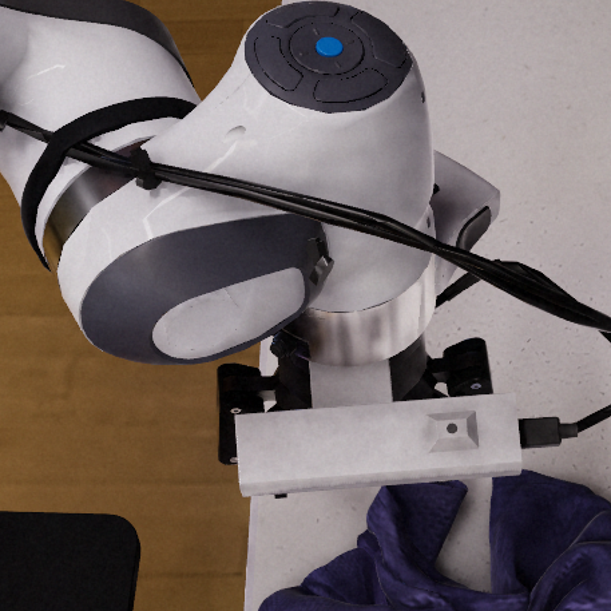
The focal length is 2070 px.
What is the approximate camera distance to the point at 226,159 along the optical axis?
0.86 meters

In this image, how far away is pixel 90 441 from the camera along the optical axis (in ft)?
7.73

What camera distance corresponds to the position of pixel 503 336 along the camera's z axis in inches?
52.92

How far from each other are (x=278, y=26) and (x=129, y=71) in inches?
3.04

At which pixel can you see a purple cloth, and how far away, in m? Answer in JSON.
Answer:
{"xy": [556, 594], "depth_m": 1.183}

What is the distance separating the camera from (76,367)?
2418mm

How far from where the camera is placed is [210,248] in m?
0.86

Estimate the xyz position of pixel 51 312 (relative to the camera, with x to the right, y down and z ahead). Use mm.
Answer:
(-303, 8, 2468)

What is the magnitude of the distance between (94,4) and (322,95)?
0.14 m

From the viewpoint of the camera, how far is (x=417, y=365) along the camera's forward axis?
1030 mm

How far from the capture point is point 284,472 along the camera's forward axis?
958 millimetres

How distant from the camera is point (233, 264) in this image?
0.87 meters

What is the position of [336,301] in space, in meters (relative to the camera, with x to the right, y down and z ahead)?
(0.014, -0.002, 0.944)
